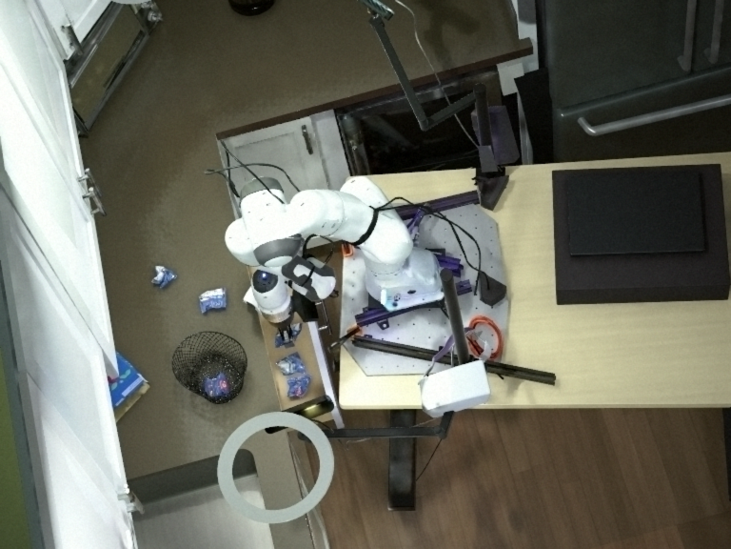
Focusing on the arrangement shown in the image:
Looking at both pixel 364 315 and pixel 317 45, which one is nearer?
pixel 364 315

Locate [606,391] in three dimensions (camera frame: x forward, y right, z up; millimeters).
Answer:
(4366, 616, -298)

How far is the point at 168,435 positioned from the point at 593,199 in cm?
126.4

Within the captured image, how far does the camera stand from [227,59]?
16.107ft

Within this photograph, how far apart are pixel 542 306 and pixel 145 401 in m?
1.068

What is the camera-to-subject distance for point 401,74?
432.9 cm

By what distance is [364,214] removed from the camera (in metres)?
4.114

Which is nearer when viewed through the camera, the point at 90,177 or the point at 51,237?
the point at 51,237

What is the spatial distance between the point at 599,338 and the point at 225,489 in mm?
1942

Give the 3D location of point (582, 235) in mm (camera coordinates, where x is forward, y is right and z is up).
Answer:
(4442, 565, 100)

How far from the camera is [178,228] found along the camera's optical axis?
4.677 metres

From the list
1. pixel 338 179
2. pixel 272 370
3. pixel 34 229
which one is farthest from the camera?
pixel 338 179

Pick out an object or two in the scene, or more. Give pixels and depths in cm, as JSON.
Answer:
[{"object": "white rounded box", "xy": [461, 391], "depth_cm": 407.7}, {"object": "black basket", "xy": [213, 398], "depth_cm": 436.5}]

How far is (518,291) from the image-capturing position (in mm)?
4522

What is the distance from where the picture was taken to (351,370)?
4.478 m

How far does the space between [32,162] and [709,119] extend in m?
2.399

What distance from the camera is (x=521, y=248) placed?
15.017 ft

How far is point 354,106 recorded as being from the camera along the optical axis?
16.150 feet
